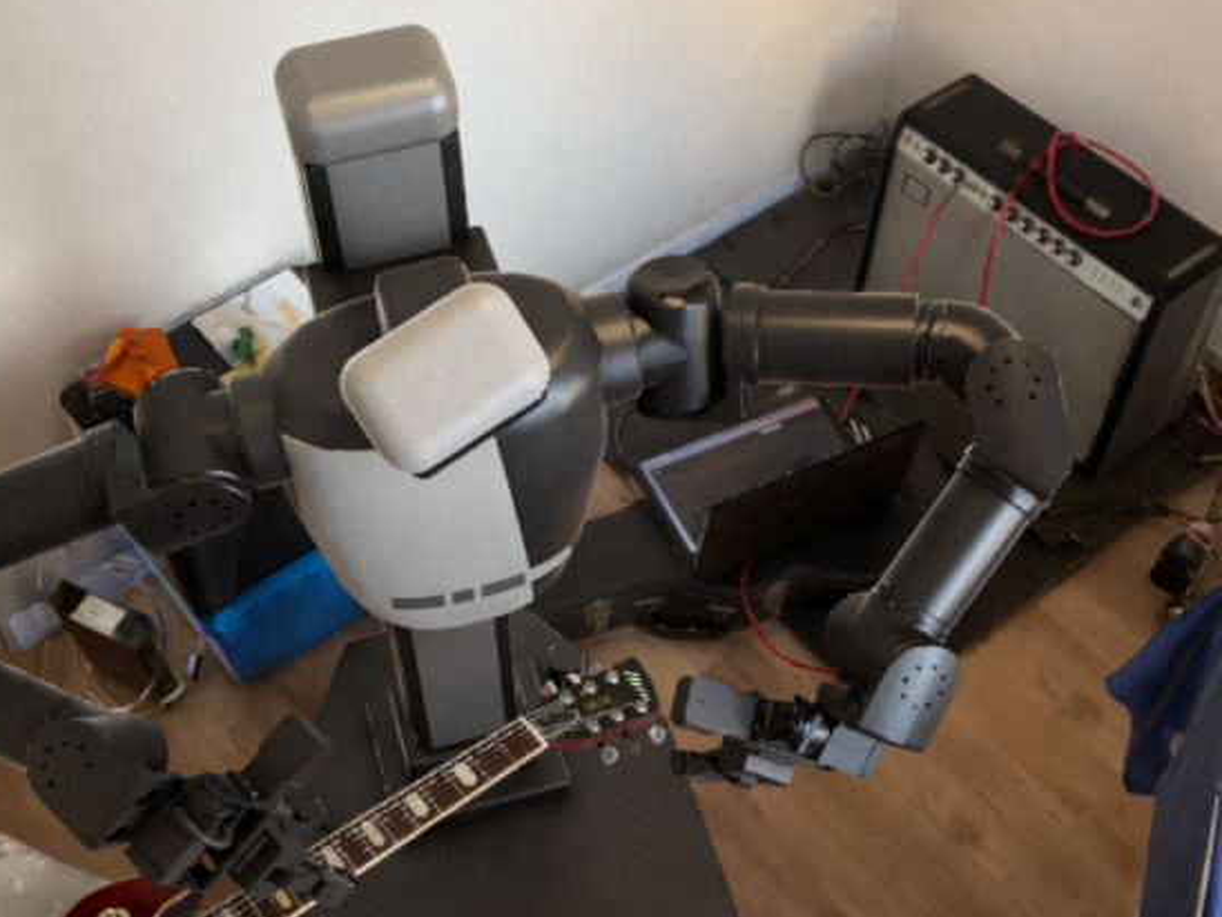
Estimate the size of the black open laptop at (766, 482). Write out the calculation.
Physical span ~ 46.9 cm
Opposite edges: (658, 526), (925, 419)
Apparent span = sqrt((925 - 658)**2 + (526 - 419)**2) = 288 px
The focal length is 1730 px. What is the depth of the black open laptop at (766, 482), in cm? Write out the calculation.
Distance = focal length * physical span / apparent span = 1730 * 46.9 / 288 = 281.7 cm
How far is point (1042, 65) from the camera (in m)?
3.178
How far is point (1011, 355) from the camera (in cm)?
145.2
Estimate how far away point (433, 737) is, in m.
2.331
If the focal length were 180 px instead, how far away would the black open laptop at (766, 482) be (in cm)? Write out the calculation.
Distance = focal length * physical span / apparent span = 180 * 46.9 / 288 = 29.3 cm
